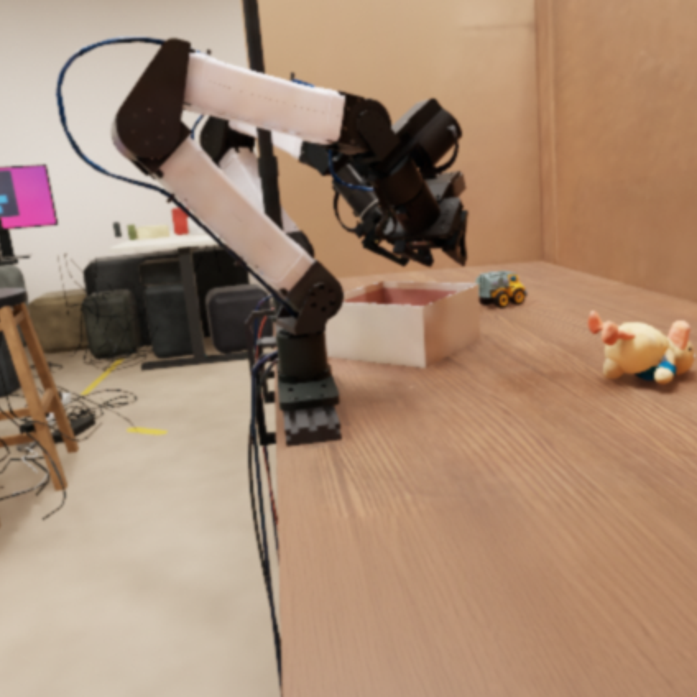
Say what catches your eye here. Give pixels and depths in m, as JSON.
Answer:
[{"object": "grey container box", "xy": [424, 308], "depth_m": 0.925}]

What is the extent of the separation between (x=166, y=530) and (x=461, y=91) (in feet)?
5.224

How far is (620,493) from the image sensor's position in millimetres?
543

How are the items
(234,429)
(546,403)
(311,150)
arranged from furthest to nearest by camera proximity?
(234,429)
(311,150)
(546,403)

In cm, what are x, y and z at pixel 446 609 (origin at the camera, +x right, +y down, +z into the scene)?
(6.4, 16.9, 42.0)

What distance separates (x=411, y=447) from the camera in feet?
2.210

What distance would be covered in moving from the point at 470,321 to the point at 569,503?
0.547m

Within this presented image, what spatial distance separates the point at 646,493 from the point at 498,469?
0.427 feet

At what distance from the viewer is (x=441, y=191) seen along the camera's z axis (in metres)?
0.888

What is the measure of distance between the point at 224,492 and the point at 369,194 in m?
1.496

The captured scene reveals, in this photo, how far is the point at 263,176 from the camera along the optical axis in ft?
3.320

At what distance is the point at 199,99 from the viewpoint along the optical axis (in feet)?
2.291

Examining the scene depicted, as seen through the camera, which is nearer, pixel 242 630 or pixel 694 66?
pixel 694 66

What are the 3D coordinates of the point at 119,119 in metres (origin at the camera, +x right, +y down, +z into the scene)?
(-0.228, -0.229, 0.662)

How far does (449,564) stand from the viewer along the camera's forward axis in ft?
1.532

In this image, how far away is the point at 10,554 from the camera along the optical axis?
203.2 centimetres

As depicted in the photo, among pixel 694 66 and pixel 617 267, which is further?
pixel 617 267

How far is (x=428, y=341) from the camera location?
0.941 metres
